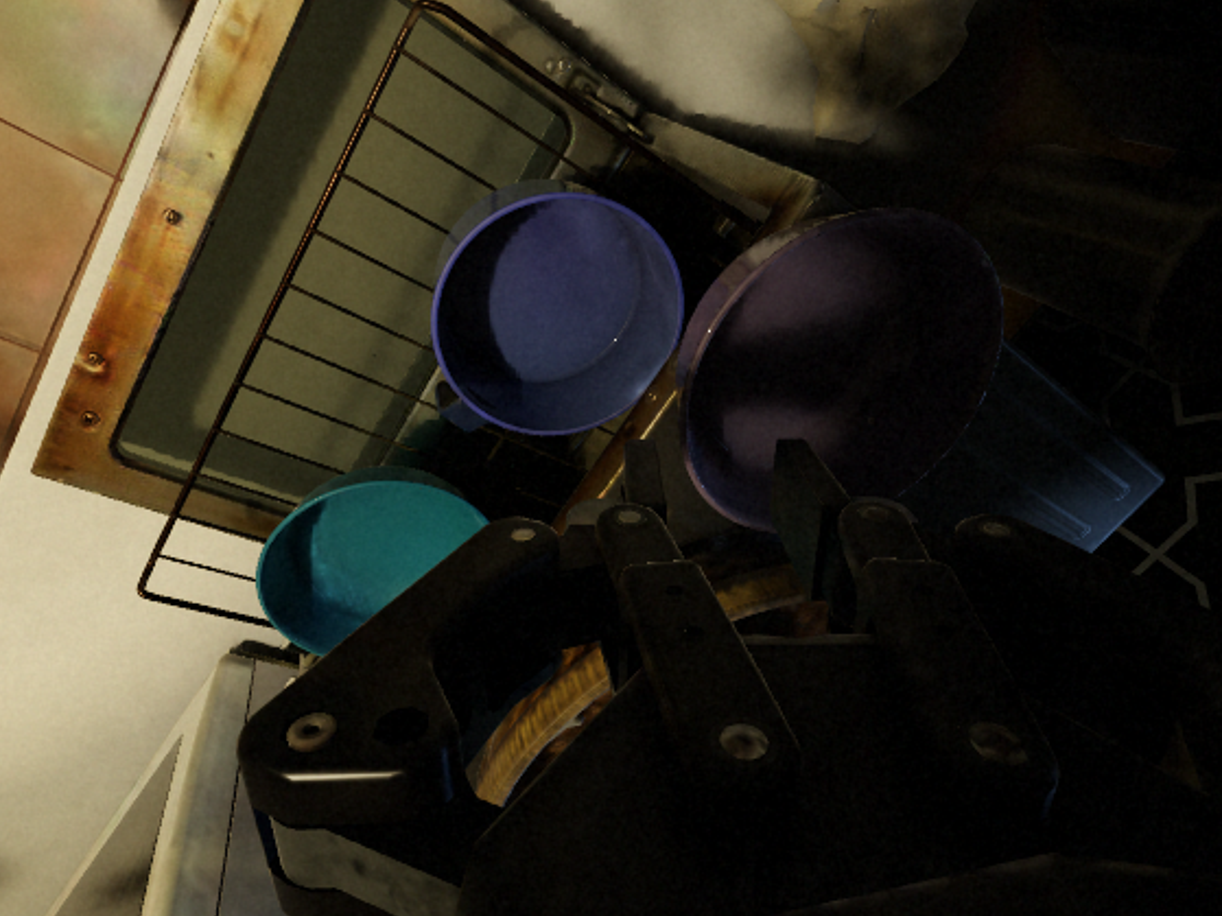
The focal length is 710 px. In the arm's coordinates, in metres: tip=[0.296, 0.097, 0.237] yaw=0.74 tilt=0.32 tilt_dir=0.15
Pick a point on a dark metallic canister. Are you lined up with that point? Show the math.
Dark metallic canister: at (1179, 232)
Where the gripper would land: (544, 249)
Error right in the image ≈ 0.382 m
Error up in the image ≈ -0.019 m (as if seen from straight overhead; perspective puts the point's pixel above the landing spot)
Image right, in the arm's axes = (cos(yaw), sin(yaw)) = (cos(0.74), sin(0.74)) = (0.738, 0.674)
Image up, in the arm's axes = (-sin(yaw), cos(yaw)) = (-0.674, 0.738)
Move = error right · image right + error up · image up = 0.382 · (0.738, 0.674) + (-0.019) · (-0.674, 0.738) = (0.295, 0.243) m
New position = tip + move = (0.296, 0.097) + (0.295, 0.243) = (0.591, 0.340) m
Distance to move = √(0.295² + 0.243²) = 0.382 m
Lined up (within 0.02 m)? 0.382 ≥ 0.02, so no
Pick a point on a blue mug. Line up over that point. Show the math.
Blue mug: at (602, 320)
Where the gripper would land: (544, 249)
Error right in the image ≈ 0.027 m
Error up in the image ≈ -0.038 m
Image right, in the arm's axes = (cos(yaw), sin(yaw)) = (cos(0.74), sin(0.74)) = (0.738, 0.674)
Image up, in the arm's axes = (-sin(yaw), cos(yaw)) = (-0.674, 0.738)
Move = error right · image right + error up · image up = 0.027 · (0.738, 0.674) + (-0.038) · (-0.674, 0.738) = (0.046, -0.010) m
New position = tip + move = (0.296, 0.097) + (0.046, -0.010) = (0.342, 0.087) m
Distance to move = √(0.046² + (-0.010)²) = 0.047 m
Lined up before moving (within 0.02 m)? 0.047 ≥ 0.02, so no
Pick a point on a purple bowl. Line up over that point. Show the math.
Purple bowl: at (908, 289)
Where the gripper would land: (544, 249)
Error right in the image ≈ 0.109 m
Error up in the image ≈ 0.009 m (as if seen from straight overhead; perspective puts the point's pixel below the landing spot)
Image right, in the arm's axes = (cos(yaw), sin(yaw)) = (cos(0.74), sin(0.74)) = (0.738, 0.674)
Image up, in the arm's axes = (-sin(yaw), cos(yaw)) = (-0.674, 0.738)
Move = error right · image right + error up · image up = 0.109 · (0.738, 0.674) + 0.009 · (-0.674, 0.738) = (0.074, 0.080) m
New position = tip + move = (0.296, 0.097) + (0.074, 0.080) = (0.370, 0.177) m
Distance to move = √(0.074² + 0.080²) = 0.109 m
Lined up before moving (within 0.02 m)? 0.109 ≥ 0.02, so no
